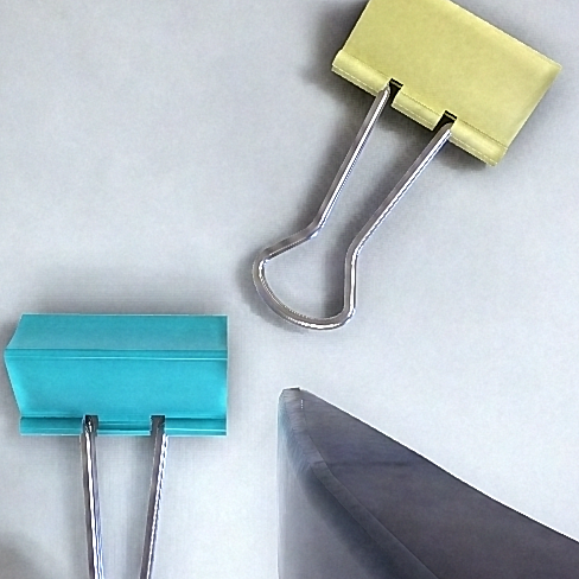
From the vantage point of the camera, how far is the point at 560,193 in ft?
0.40

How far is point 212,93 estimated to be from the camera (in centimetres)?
12.0

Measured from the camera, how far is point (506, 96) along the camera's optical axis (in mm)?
115

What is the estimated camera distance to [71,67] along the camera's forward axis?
11.9 centimetres

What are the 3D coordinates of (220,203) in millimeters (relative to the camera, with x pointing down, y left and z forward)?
(-12, 10, 117)

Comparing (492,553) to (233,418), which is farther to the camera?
(233,418)

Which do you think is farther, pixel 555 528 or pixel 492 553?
pixel 555 528

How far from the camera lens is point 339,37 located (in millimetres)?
123

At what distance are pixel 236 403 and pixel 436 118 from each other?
0.153 ft

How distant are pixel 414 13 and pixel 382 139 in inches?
0.67

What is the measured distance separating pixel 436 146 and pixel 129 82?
4.4 cm

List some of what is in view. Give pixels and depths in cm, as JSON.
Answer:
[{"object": "yellow clip", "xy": [432, 69], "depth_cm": 11.6}, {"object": "teal clip", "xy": [112, 385], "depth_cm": 10.2}]

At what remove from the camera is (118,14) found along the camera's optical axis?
0.12m

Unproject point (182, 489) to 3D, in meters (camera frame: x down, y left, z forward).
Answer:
(0.026, 0.014, 0.110)

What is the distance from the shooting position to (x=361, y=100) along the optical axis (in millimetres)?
122

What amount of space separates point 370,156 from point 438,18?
2.0 centimetres

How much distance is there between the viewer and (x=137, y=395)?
0.339 feet

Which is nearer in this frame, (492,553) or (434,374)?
(492,553)
